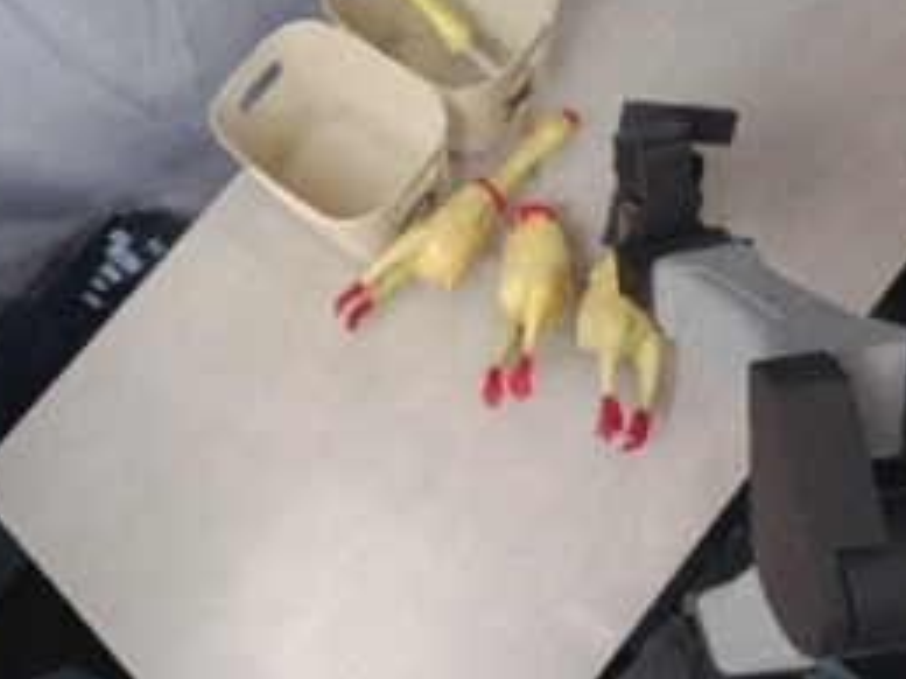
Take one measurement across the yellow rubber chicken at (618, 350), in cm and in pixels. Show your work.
Actual size: about 8.4 cm
Opposite edges: (581, 350), (664, 350)
Size in pixels = 664 - 581 = 83 px
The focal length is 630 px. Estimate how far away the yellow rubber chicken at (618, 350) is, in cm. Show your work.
Depth = focal length * actual size / size in pixels = 630 * 8.4 / 83 = 63.8 cm
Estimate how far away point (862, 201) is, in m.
0.685
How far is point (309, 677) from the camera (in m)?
0.672
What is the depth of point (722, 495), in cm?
64.0
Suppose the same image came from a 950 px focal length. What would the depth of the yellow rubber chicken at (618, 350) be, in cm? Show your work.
Depth = focal length * actual size / size in pixels = 950 * 8.4 / 83 = 96.1 cm
